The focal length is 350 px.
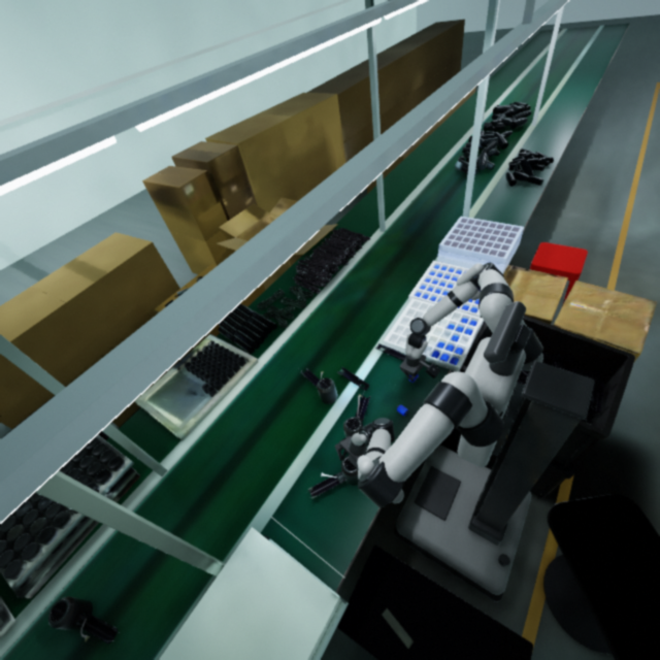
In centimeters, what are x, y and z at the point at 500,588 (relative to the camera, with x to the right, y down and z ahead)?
(67.2, 101.7, 138.5)

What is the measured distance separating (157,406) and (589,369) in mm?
1959

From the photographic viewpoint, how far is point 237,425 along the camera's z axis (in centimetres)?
147.6

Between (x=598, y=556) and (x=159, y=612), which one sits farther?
(x=598, y=556)

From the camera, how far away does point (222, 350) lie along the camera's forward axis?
5.668 ft

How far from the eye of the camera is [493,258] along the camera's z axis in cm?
179.9

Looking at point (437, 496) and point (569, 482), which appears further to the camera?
point (569, 482)

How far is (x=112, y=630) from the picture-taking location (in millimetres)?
1034

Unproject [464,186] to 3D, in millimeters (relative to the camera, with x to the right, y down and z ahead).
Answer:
(975, -1043, 2550)

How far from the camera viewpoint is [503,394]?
0.821 m

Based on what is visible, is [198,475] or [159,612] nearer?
[159,612]

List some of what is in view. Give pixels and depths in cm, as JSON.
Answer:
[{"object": "brown carton", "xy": [586, 300], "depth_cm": 168.3}]

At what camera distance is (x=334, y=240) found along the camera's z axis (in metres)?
2.204

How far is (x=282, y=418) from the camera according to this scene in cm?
146.6

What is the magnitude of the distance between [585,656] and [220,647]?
1.423 m

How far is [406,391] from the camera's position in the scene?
1455 millimetres

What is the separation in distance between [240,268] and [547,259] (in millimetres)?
2376

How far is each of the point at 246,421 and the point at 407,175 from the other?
2.293m
